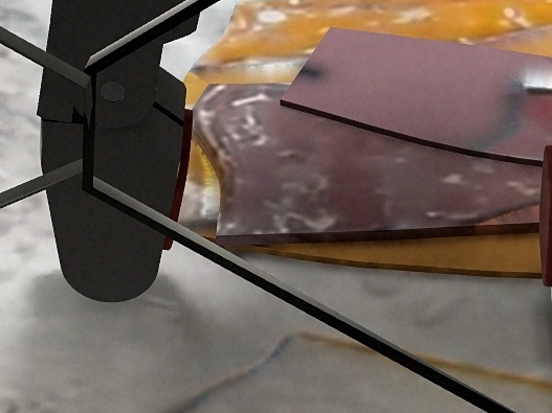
By my estimate, the flat mauve shard seen at (378, 76) is 37.2 inches from the camera.
The depth of the point at (329, 227) is 35.4 inches.
The 3D distance between the flat mauve shard seen at (378, 76) and the point at (300, 374) comes to 4.6 inches.
The range from the camera to the point at (438, 210) is 35.7 inches.
Measured from the camera, the point at (367, 351) is 34.4 inches away.
Along the camera's viewing axis, the point at (300, 374) is 34.1 inches out.
The straight-line distance between the point at (539, 93) and the point at (329, 227) is 3.2 inches.
From where the picture was taken, the point at (536, 185) is about 36.0 inches away.
